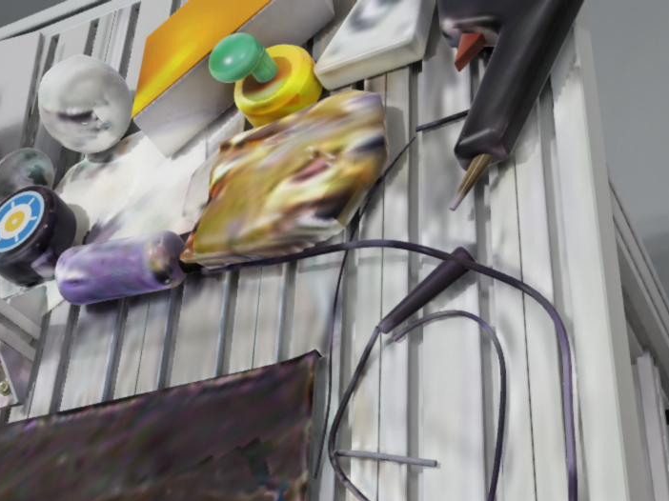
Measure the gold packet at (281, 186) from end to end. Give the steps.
True size: about 13.9 cm
Edge pixels: (193, 222), (388, 144)
Size in pixels = sqrt((388 - 193)^2 + (222 - 144)^2) = 210 px
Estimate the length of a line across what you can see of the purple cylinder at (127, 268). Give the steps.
True size: about 4.0 cm
Edge pixels: (122, 238), (133, 295)
Size in pixels = sqrt((133 - 122)^2 + (295 - 238)^2) = 58 px
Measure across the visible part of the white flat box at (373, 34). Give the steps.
True size: about 8.0 cm
Edge pixels: (324, 51), (432, 15)
Size in pixels = sqrt((432 - 324)^2 + (51 - 15)^2) = 114 px
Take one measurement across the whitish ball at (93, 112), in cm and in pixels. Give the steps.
True size: about 7.3 cm
Edge pixels: (50, 69), (120, 139)
Size in pixels = sqrt((120 - 50)^2 + (139 - 69)^2) = 99 px
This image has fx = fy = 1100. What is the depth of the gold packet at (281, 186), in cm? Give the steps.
Depth = focal length * true size / size in pixels = 1100 * 13.9 / 210 = 72.8 cm
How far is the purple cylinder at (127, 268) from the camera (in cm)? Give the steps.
Depth = focal length * true size / size in pixels = 1100 * 4.0 / 58 = 75.9 cm
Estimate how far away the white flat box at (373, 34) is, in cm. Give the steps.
Depth = focal length * true size / size in pixels = 1100 * 8.0 / 114 = 77.2 cm
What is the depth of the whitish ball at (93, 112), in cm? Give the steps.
Depth = focal length * true size / size in pixels = 1100 * 7.3 / 99 = 81.1 cm
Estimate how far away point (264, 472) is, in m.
0.635
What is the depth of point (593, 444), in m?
0.555
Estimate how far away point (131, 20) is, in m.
0.967
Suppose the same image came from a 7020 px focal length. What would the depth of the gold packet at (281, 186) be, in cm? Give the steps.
Depth = focal length * true size / size in pixels = 7020 * 13.9 / 210 = 464.7 cm
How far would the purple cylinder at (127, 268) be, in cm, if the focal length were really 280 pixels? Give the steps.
Depth = focal length * true size / size in pixels = 280 * 4.0 / 58 = 19.3 cm
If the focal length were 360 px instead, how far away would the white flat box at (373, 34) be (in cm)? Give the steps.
Depth = focal length * true size / size in pixels = 360 * 8.0 / 114 = 25.3 cm
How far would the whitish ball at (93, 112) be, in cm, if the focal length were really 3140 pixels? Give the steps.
Depth = focal length * true size / size in pixels = 3140 * 7.3 / 99 = 231.5 cm
